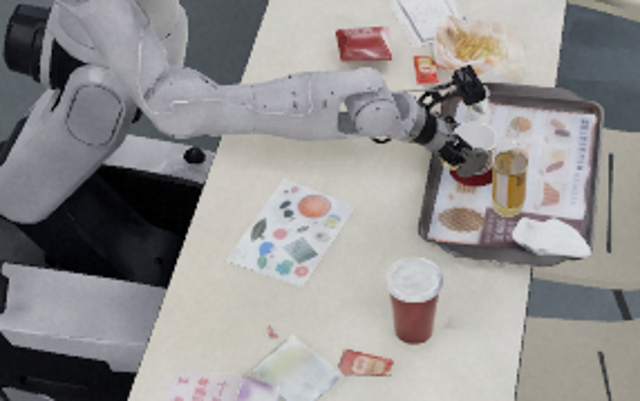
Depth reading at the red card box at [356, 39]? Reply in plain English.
It's 2.85 metres away.
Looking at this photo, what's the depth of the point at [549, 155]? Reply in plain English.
Somewhere near 2.66 metres.
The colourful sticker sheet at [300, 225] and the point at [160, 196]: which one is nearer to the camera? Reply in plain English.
It looks like the colourful sticker sheet at [300, 225] is nearer.
